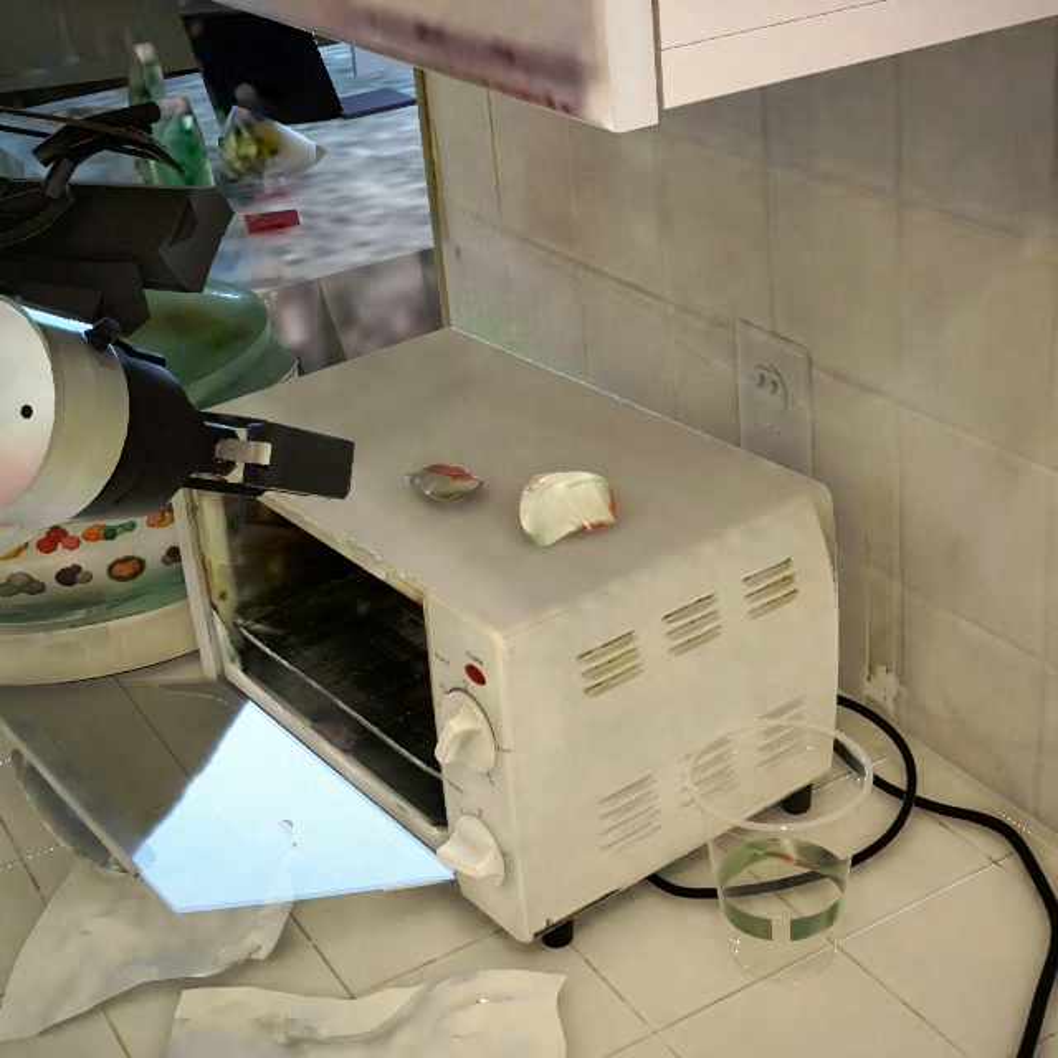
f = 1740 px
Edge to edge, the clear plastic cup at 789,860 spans 7 centimeters.
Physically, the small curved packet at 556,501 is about 5 centimeters in length.
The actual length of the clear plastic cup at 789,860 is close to 13 centimeters.
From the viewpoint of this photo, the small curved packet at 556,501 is 89 centimeters away.
